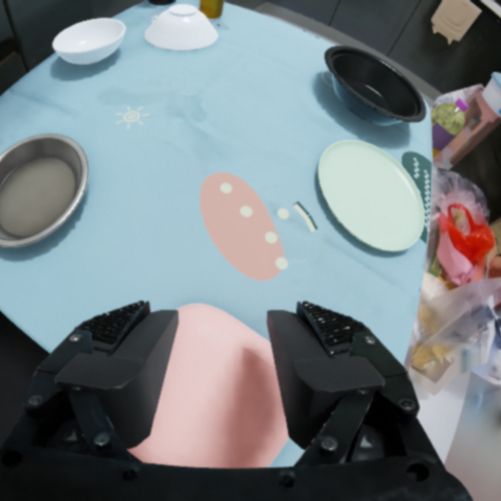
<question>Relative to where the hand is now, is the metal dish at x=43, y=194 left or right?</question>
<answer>left</answer>
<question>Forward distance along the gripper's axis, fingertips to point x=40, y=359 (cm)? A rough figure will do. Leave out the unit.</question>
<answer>16</answer>
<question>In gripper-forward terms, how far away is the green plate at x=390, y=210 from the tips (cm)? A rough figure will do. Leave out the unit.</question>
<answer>14</answer>
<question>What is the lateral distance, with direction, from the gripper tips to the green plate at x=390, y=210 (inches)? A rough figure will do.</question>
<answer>right 7</answer>
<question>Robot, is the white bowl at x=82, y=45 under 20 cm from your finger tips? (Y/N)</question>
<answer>N.</answer>
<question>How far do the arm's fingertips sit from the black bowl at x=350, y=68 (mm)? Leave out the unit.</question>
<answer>409</answer>
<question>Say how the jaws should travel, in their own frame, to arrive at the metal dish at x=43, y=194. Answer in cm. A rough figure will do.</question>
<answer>left 17, up 7 and forward 9</answer>
